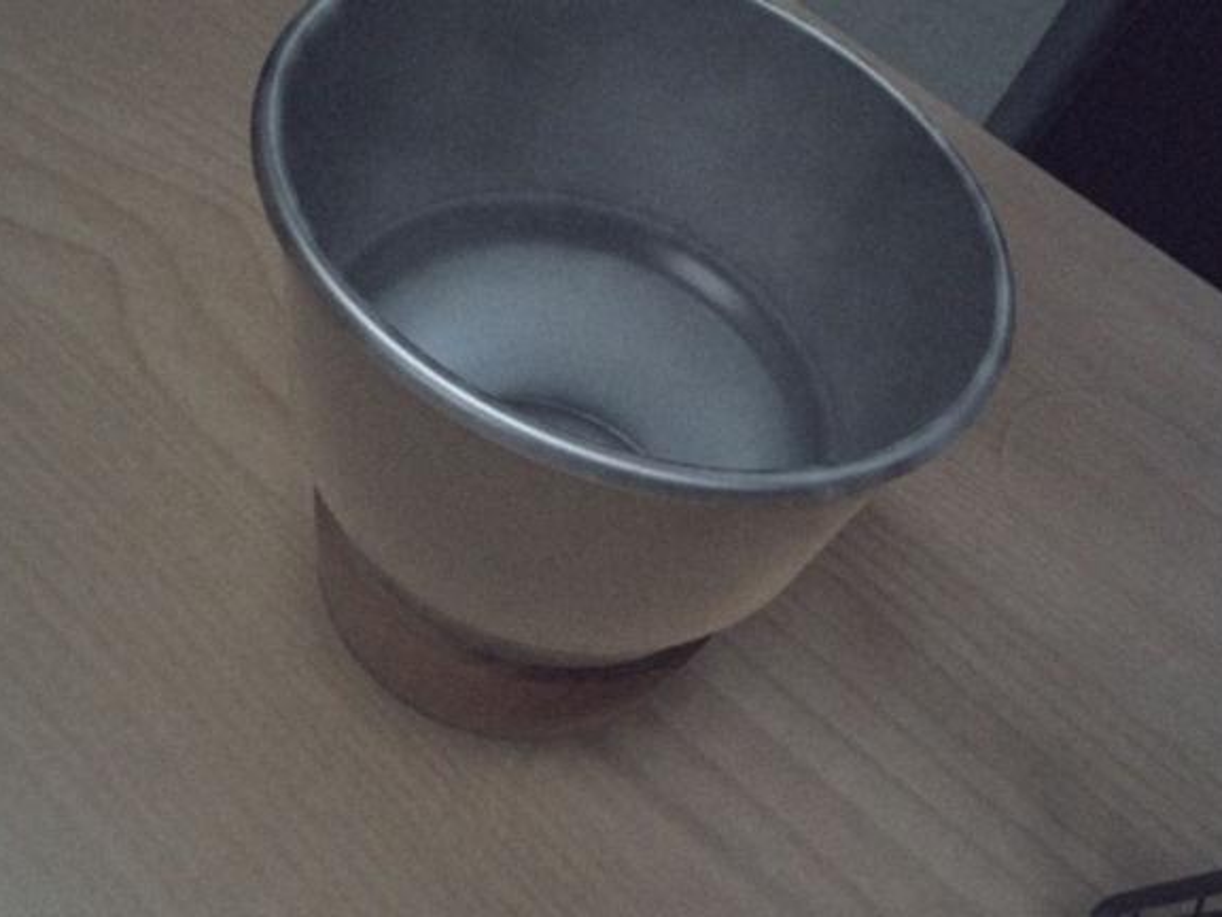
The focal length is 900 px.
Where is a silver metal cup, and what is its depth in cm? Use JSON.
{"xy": [592, 355], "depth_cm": 16.1}
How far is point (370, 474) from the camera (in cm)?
8.6
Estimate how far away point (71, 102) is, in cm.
18.2
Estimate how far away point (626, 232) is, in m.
0.142
